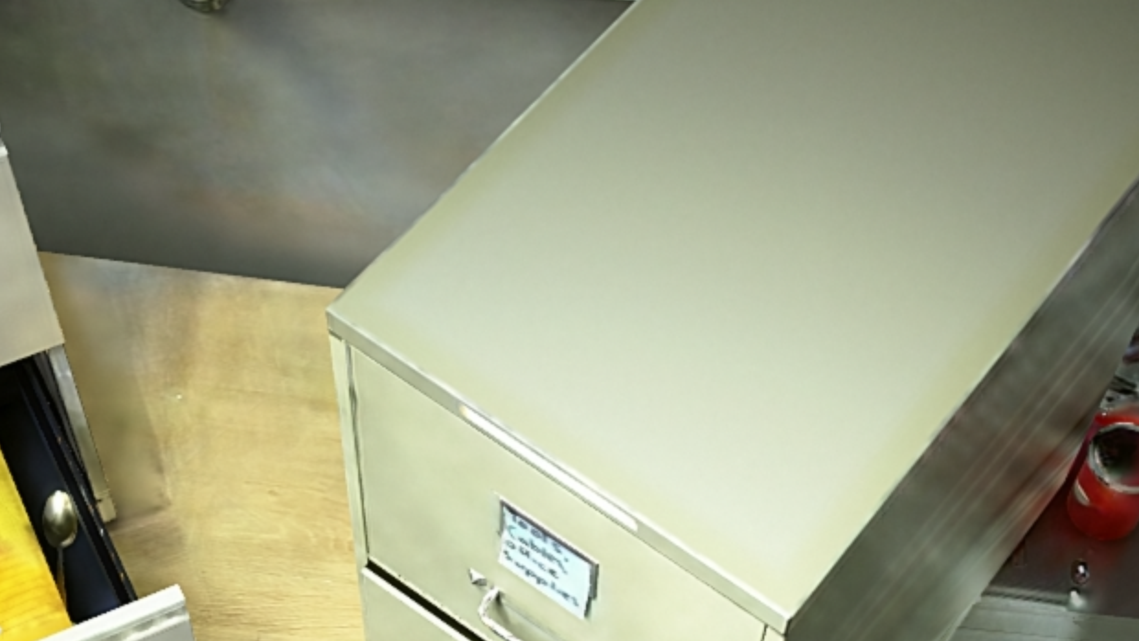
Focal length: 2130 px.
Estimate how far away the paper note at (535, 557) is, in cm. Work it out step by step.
True size ≈ 7.6 cm
Opposite edges: (501, 533), (587, 593)
Size in the image = √((587 − 501)² + (593 − 533)²) = 105 px
Distance = focal length × true size / size in the image = 2130 × 7.6 / 105 = 154.2 cm
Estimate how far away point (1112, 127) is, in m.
1.544
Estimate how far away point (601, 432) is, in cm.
139.5
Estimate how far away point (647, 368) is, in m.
1.421
